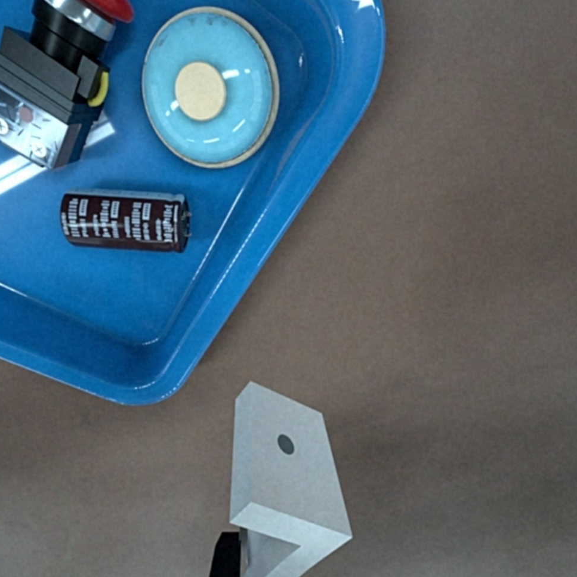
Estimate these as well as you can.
quick q: point (227, 241) farther from cam than the light blue bell at (218, 53)? yes
Range to point (205, 380)? No need to be exact. Spell it out. twenty-six centimetres
Which has the larger depth value, point (182, 98) or the maroon electrolytic capacitor at (119, 216)? the maroon electrolytic capacitor at (119, 216)
Estimate depth: point (375, 37). No need to be exact. Spell it out. thirteen centimetres
Out of point (424, 551) and point (514, 117), which is closer in? point (514, 117)
Let me know the depth of point (133, 277). No need to be exact. Spell it out. twenty centimetres
